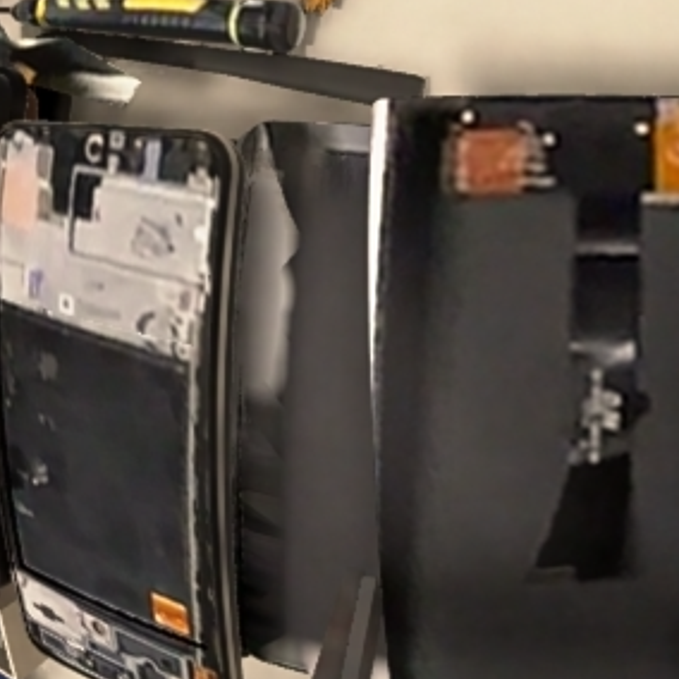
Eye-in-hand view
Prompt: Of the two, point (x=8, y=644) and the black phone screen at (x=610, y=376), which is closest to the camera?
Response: It looks like the black phone screen at (x=610, y=376) is nearer.

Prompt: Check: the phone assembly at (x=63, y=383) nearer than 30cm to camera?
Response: Yes

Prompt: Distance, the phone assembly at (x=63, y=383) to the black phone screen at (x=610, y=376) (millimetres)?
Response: Approximately 126mm.

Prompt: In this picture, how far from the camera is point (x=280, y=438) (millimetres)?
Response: Its depth is about 160mm.

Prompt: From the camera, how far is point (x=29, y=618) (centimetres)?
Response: The camera is 17.5cm from point (x=29, y=618).

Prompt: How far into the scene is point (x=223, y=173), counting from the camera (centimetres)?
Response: The camera is 12.2cm from point (x=223, y=173).

